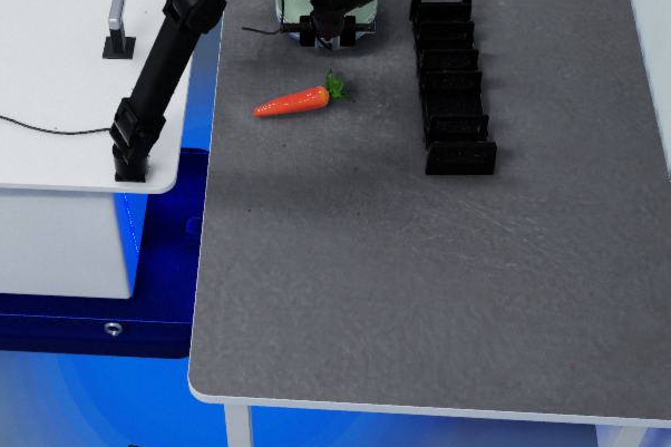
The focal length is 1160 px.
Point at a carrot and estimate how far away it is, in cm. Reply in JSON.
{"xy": [298, 104], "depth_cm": 212.6}
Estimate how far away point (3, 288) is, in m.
2.596
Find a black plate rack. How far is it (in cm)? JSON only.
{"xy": [455, 114], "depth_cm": 211.5}
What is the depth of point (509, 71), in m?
2.197
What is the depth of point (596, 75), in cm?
218.3
